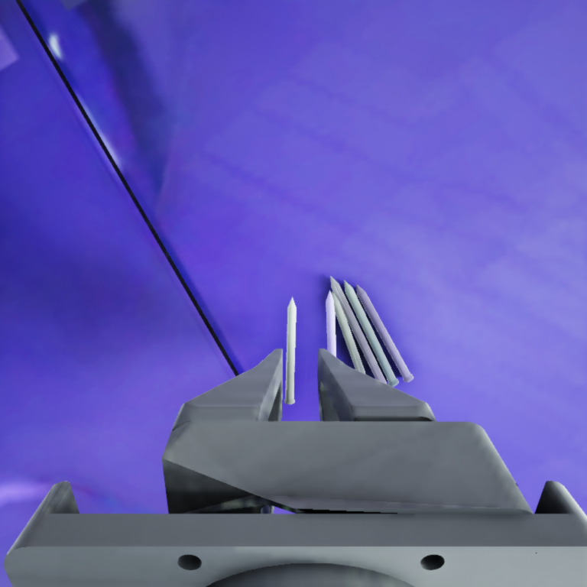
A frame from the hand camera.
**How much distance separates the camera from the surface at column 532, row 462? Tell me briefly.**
199 mm from the camera.

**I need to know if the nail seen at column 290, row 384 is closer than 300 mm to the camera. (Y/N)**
Y

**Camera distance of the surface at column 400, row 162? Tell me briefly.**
Approximately 174 mm.

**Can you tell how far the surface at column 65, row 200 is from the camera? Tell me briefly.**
Maybe 177 mm.

